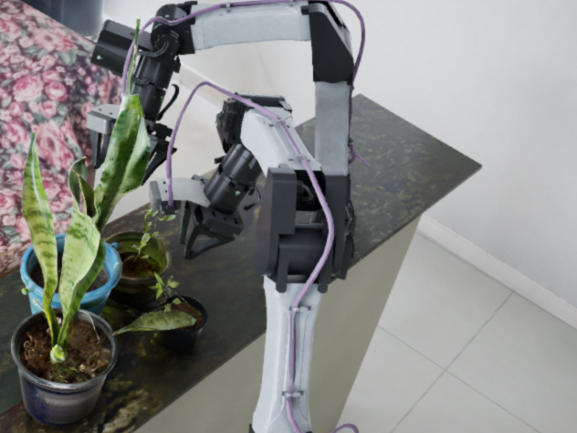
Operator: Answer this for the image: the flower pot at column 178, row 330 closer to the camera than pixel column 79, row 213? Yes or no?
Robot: no
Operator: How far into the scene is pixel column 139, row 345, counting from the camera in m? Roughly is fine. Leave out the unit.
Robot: 1.4
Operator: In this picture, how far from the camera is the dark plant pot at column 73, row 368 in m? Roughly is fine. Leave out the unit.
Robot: 1.2
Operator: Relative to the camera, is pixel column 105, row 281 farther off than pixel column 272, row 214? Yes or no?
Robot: yes
